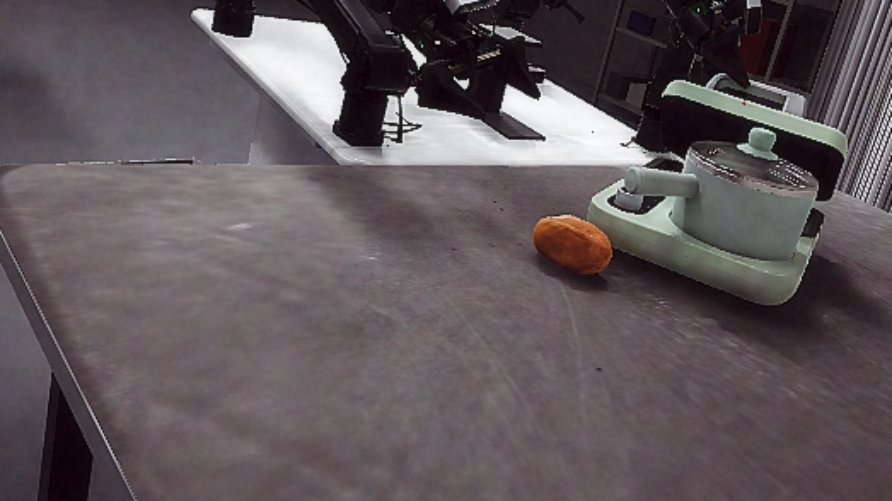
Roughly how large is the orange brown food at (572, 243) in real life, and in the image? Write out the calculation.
True span ≈ 9.2 cm
Opposite edges: (535, 225), (608, 262)
Span in pixels = √((608 − 535)² + (262 − 225)²) = 82 px
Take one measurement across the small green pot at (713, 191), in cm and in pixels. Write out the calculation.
True span ≈ 21.6 cm
Opposite edges: (625, 175), (803, 229)
Span in pixels = √((803 − 625)² + (229 − 175)²) = 186 px
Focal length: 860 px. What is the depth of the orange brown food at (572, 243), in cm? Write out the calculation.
Distance = focal length × true span / span in pixels = 860 × 9.2 / 82 = 96.5 cm
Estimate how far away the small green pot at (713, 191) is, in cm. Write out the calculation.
Distance = focal length × true span / span in pixels = 860 × 21.6 / 186 = 99.9 cm
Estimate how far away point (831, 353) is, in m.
0.919
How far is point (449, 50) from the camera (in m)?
1.017
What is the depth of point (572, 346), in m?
0.787
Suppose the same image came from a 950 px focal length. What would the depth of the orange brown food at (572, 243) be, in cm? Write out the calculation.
Distance = focal length × true span / span in pixels = 950 × 9.2 / 82 = 106.6 cm
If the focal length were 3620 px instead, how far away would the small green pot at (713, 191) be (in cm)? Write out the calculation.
Distance = focal length × true span / span in pixels = 3620 × 21.6 / 186 = 420.4 cm
